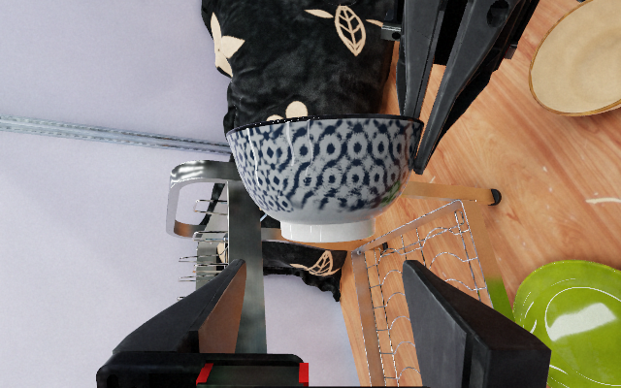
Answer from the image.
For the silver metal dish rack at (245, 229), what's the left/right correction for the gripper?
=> 0.07 metres left.
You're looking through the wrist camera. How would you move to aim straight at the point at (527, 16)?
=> 0.11 metres right; 0.14 metres up.
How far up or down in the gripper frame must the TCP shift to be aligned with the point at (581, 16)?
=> 0.19 metres up.
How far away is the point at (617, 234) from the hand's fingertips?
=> Roughly 0.34 metres.
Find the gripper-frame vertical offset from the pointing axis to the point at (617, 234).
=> 0.02 metres down.
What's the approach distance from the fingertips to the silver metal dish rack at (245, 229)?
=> Roughly 0.12 metres.
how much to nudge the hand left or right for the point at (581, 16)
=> 0.26 metres right.
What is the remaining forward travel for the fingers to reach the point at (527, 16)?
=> Roughly 0.02 metres.
